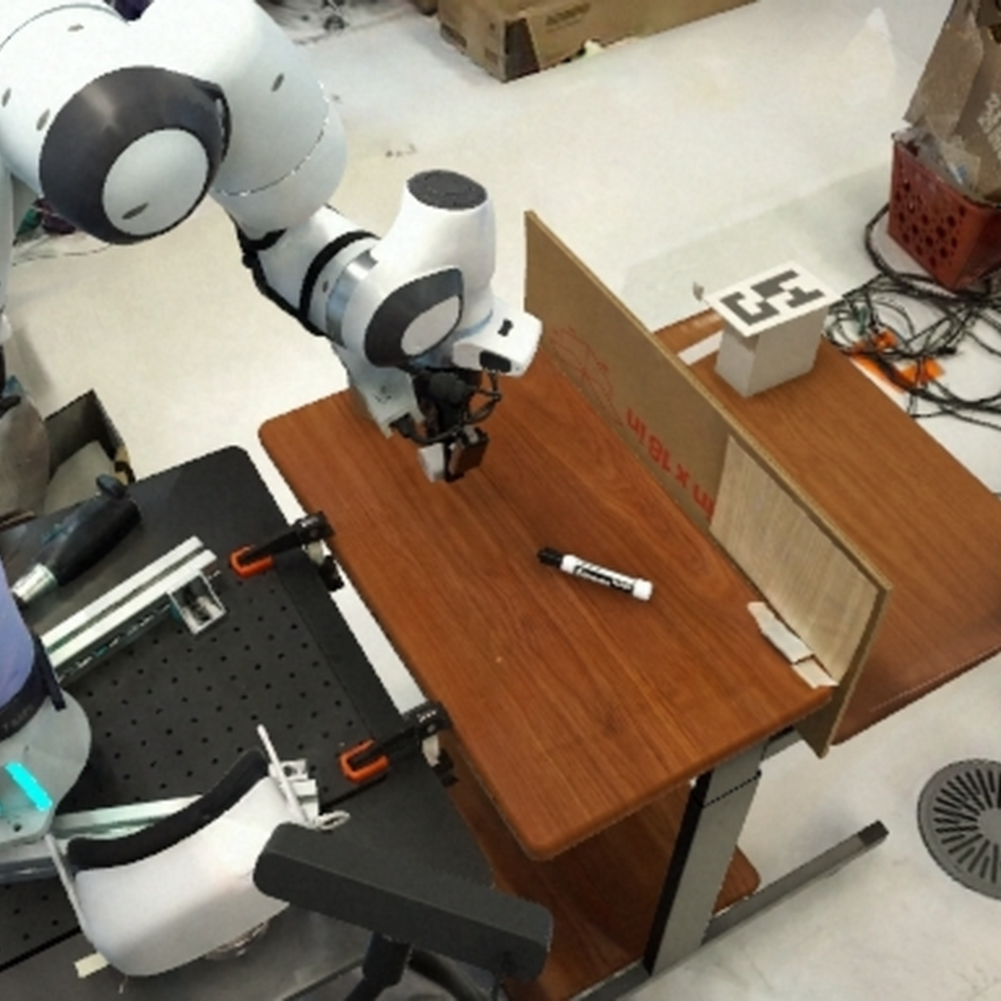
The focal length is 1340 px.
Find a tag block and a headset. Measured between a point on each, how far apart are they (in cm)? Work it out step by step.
Tag block: pixel (767, 324), depth ≈ 163.2 cm
Headset: pixel (188, 913), depth ≈ 101.6 cm
Gap in the image plane ≈ 77.7 cm
Depth gap = 163.2 - 101.6 = 61.6 cm
Total distance = √(gap in the image plane² + depth gap²) = √(77.7² + 61.6²) = 99.2 cm
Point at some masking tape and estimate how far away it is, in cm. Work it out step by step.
Position in the image: (783, 634)
Edges: (755, 602), (823, 685)
Size in pixels = √((823 - 755)² + (685 - 602)²) = 107 px
Actual size ≈ 10.7 cm
Depth = focal length × actual size / size in pixels = 1340 × 10.7 / 107 = 134.0 cm
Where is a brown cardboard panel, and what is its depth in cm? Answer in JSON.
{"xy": [838, 600], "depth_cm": 124.8}
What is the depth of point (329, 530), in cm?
140.9
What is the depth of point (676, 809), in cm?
196.8
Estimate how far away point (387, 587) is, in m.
1.36
